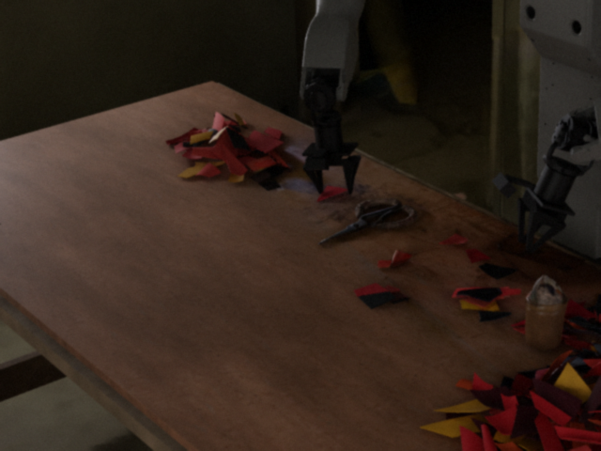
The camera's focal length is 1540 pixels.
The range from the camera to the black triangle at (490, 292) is 278 centimetres.
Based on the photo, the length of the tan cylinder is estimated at 13 centimetres.
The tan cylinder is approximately 7 centimetres in width.
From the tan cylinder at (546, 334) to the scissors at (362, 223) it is 59 centimetres.
